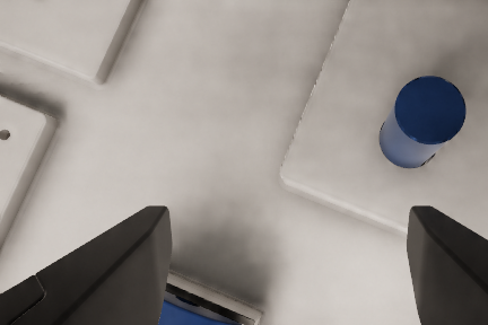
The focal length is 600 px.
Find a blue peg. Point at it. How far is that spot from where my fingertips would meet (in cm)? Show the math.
Where the fingertips would meet: pixel (289, 230), depth ≈ 12.2 cm
Blue peg: pixel (432, 107), depth ≈ 13.6 cm
Forward = object depth - fingertip depth = 13.6 - 12.2 = 1.4 cm
Right of the fingertips ≈ 3.2 cm
Down from the fingertips ≈ -2.6 cm
Distance = √(forward² + right² + down²) = √(1.4² + 3.2² + (-2.6)²) = 4.4 cm
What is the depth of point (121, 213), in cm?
18.6
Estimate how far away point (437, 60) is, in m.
0.17
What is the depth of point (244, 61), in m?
0.19
